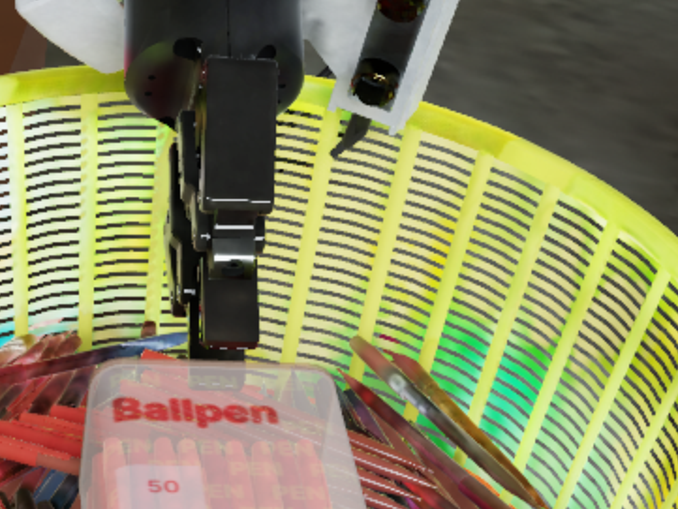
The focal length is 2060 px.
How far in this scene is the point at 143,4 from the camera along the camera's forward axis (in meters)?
0.83

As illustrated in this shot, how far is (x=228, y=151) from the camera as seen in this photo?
76.6cm

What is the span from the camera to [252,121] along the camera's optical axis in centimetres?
76.9

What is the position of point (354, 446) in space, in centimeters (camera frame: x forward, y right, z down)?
(91.9, 0.7, 8.5)

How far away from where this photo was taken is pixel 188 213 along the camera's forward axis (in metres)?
0.83

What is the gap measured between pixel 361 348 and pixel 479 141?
0.12m

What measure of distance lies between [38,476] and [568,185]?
0.27m

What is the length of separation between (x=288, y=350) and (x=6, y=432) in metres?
0.19

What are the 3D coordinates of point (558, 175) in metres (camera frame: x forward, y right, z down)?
(0.930, 0.099, -0.036)

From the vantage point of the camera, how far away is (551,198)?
934 mm

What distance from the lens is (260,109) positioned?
770mm

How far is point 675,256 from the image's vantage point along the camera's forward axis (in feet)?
2.89

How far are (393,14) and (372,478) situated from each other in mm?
205

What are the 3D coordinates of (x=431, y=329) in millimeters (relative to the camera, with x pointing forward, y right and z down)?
(982, 44, 36)

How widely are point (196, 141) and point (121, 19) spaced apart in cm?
11.1

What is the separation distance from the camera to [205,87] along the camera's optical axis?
0.77m

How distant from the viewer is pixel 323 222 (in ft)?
3.23
